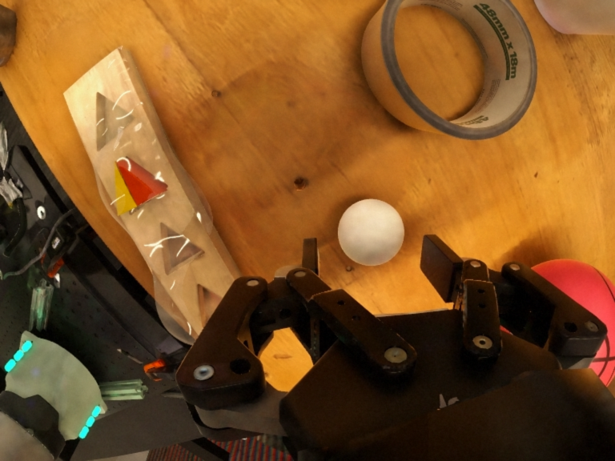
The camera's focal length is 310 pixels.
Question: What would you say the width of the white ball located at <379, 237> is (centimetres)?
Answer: 3.8 centimetres.

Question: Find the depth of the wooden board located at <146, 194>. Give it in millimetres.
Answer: 163 millimetres.

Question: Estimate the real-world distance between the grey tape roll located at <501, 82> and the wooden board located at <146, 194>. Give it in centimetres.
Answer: 22.1 centimetres.

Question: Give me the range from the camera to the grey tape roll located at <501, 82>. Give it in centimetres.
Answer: 14.5 centimetres.

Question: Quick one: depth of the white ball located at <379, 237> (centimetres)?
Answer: 16.3 centimetres.

